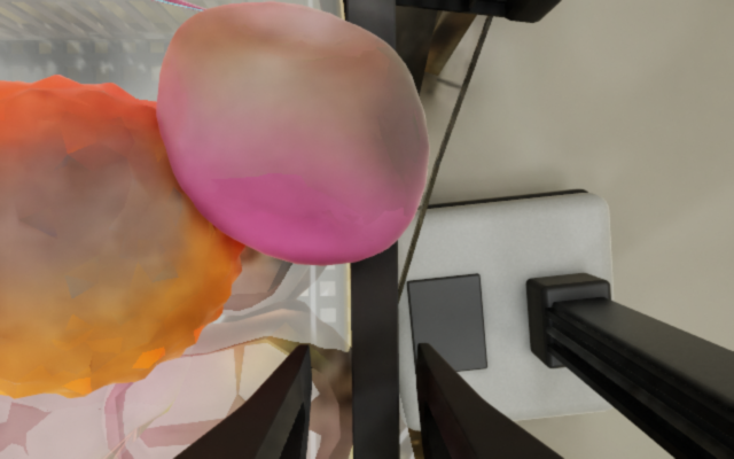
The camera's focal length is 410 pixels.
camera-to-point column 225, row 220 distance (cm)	7.4
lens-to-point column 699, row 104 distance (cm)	101.4
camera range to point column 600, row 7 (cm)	99.2
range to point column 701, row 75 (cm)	100.8
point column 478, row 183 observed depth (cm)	102.3
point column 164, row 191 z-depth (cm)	6.9
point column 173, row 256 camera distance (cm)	6.8
